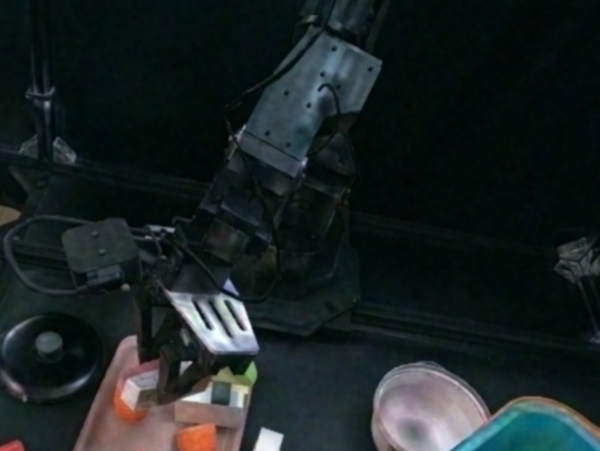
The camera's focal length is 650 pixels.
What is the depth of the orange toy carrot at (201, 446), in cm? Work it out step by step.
True size ≈ 3.6 cm
Opposite edges: (178, 446), (216, 446)
Size in the image = 216 - 178 = 38 px
Depth = focal length · true size / size in the image = 650 · 3.6 / 38 = 61.6 cm
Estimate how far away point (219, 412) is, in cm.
64.1
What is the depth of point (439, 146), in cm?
81.9
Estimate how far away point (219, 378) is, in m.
0.671
